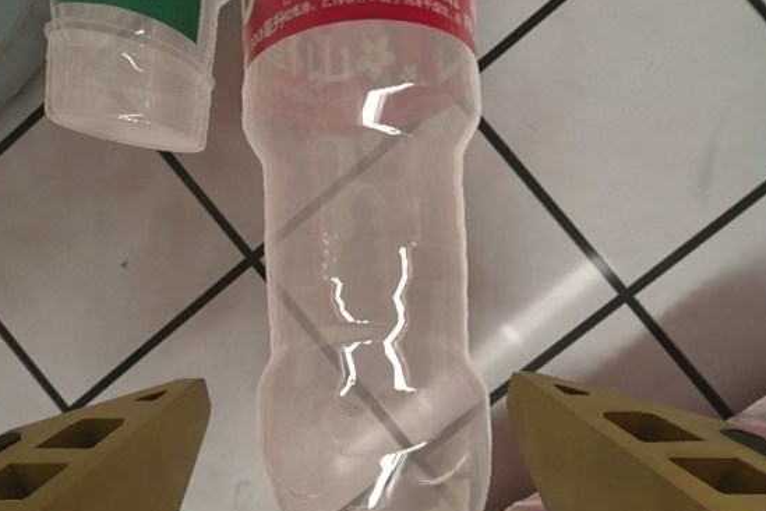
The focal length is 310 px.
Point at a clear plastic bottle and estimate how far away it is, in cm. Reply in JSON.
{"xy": [402, 127], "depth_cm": 6.2}
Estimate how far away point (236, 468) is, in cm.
12.6
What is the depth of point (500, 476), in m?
0.121
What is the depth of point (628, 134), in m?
0.115
